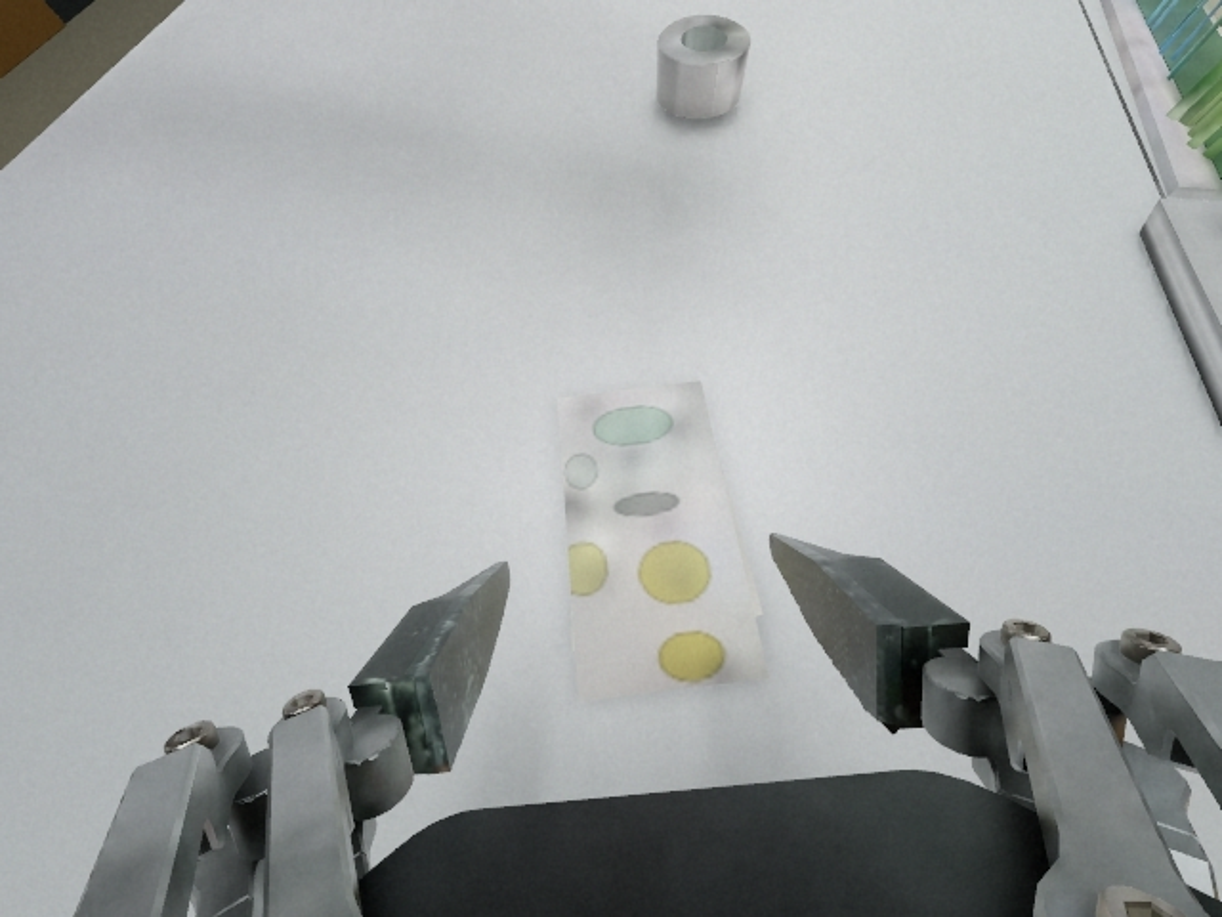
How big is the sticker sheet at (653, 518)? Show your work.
True span ≈ 13.2 cm
Edge pixels: (637, 387), (674, 689)
Span in the image = √((674 - 637)² + (689 - 387)²) = 304 px
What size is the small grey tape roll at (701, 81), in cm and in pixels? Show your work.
True span ≈ 6.1 cm
Edge pixels: (657, 65), (746, 68)
Span in the image = √((746 - 657)² + (68 - 65)²) = 89 px
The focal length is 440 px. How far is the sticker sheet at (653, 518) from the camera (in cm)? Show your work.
Depth = focal length · true span / span in the image = 440 · 13.2 / 304 = 19.1 cm
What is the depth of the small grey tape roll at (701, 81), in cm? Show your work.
Depth = focal length · true span / span in the image = 440 · 6.1 / 89 = 30.2 cm
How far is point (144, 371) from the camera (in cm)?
25.2
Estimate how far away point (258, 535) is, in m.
0.21
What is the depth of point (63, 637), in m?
0.19
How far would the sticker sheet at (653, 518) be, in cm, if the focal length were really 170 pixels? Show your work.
Depth = focal length · true span / span in the image = 170 · 13.2 / 304 = 7.4 cm
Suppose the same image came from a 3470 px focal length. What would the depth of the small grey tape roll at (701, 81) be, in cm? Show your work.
Depth = focal length · true span / span in the image = 3470 · 6.1 / 89 = 237.8 cm
